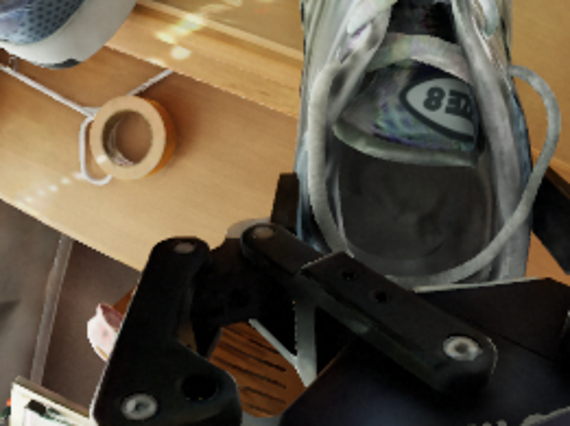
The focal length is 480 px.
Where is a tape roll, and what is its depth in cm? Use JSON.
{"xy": [99, 129], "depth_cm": 64.2}
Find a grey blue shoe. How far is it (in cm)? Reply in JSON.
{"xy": [402, 138], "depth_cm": 12.6}
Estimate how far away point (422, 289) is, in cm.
9.6
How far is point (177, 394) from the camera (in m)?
0.066
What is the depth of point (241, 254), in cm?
11.4
